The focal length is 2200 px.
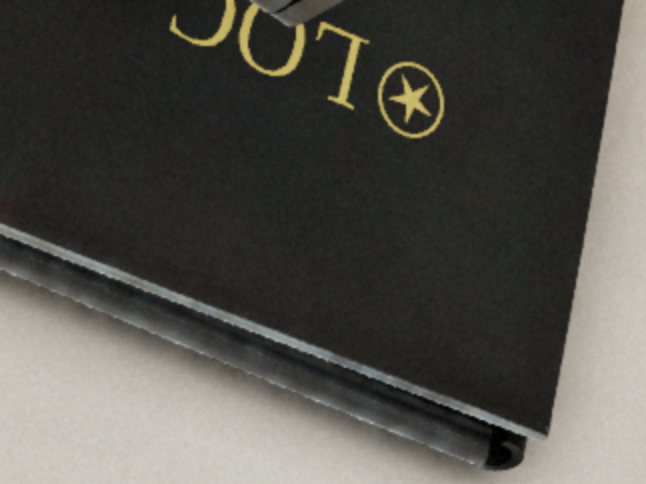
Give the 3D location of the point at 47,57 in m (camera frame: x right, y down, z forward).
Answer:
(-0.055, -0.037, 0.439)

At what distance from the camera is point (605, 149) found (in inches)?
20.37

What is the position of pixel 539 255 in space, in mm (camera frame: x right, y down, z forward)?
(46, 3, 471)

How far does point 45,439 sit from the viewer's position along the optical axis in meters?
0.431

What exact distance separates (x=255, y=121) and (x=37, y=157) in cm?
4.9

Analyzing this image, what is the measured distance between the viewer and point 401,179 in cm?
46.3

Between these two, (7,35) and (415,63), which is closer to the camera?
(7,35)

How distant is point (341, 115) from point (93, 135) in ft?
0.186

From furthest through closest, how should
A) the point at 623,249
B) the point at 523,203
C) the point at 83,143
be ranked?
the point at 623,249 > the point at 523,203 > the point at 83,143

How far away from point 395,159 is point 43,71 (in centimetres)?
7.8

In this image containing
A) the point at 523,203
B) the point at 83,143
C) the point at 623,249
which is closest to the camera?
the point at 83,143

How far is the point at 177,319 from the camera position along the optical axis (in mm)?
443

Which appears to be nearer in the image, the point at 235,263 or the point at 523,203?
the point at 235,263

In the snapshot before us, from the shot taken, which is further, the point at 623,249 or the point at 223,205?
the point at 623,249

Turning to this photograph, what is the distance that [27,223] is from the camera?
423 mm

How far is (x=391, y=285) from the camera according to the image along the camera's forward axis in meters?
0.452

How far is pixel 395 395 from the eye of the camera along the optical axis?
45.8 centimetres

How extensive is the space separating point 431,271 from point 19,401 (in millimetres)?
90

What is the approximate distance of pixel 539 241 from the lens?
47.2 centimetres

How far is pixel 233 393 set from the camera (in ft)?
1.482

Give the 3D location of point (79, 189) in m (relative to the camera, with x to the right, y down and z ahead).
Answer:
(-0.048, -0.010, 0.430)

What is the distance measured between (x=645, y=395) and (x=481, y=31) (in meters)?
0.090

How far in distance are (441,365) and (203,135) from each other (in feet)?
0.222
